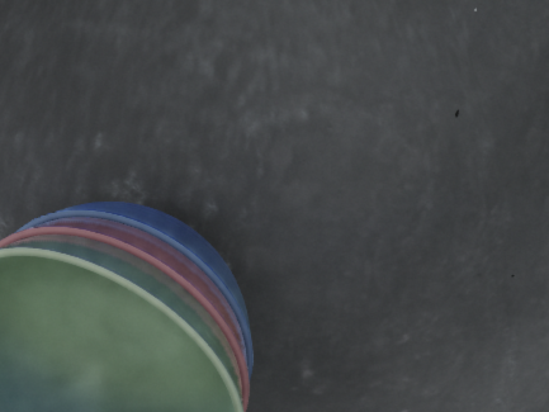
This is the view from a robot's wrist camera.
the orange-pink bowl at (190, 275) depth (from camera) - 6.6 inches
distance from the green bowl at (98, 313) to point (327, 306) - 5.6 inches
distance from the orange-pink bowl at (190, 275) to point (302, 189) - 3.9 inches
extra camera distance the green bowl at (98, 313) compared to point (209, 349) - 3.2 inches
point (511, 103) z distance from camera - 8.8 inches
